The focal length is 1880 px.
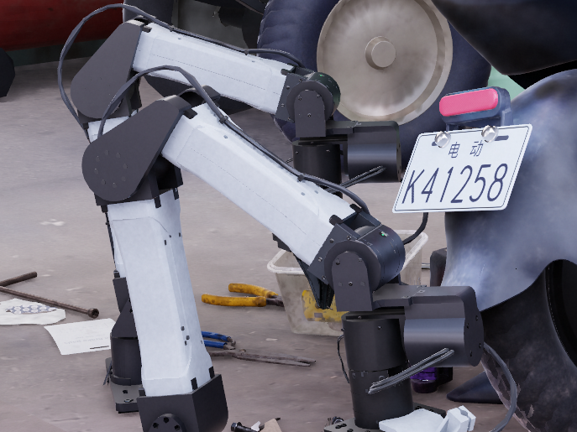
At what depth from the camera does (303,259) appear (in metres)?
1.737

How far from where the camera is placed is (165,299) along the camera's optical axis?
181.7 cm

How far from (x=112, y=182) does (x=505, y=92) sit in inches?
15.77

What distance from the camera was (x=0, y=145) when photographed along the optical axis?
4.088 metres

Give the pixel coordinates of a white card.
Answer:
(98, 330)

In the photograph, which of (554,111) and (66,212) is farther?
(66,212)

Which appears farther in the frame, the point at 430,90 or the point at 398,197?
the point at 430,90

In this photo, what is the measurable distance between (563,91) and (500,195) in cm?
16.9

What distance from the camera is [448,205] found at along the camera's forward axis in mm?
1875

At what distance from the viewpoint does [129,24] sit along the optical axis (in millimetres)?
2193

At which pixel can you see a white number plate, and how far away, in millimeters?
[473,154], 1878 millimeters

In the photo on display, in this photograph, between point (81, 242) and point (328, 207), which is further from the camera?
point (81, 242)

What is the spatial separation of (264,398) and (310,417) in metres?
0.095

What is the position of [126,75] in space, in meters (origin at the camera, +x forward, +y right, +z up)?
(2.207, -0.190, 0.165)

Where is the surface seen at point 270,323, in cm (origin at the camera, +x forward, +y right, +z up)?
(260.4, -2.6, -14.9)

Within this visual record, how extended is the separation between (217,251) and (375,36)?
657 millimetres

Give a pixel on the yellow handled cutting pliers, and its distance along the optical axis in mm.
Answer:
[223, 300], 2695 mm

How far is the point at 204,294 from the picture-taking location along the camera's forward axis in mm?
2719

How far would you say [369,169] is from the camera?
7.239 ft

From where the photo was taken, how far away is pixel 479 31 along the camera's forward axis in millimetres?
2022
